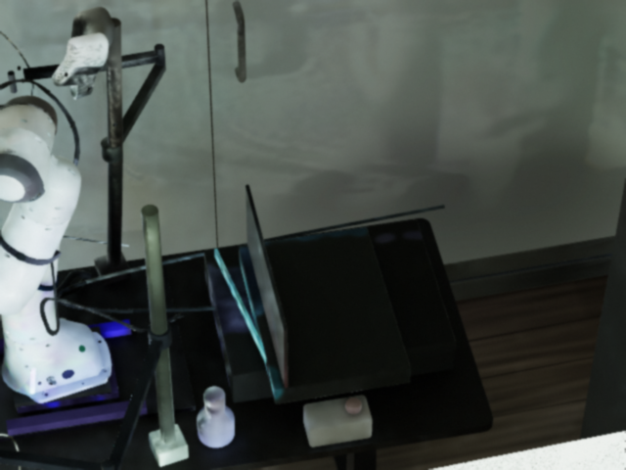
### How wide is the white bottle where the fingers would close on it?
8 centimeters

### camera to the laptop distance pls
448 centimeters

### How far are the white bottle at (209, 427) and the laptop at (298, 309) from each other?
31 centimeters

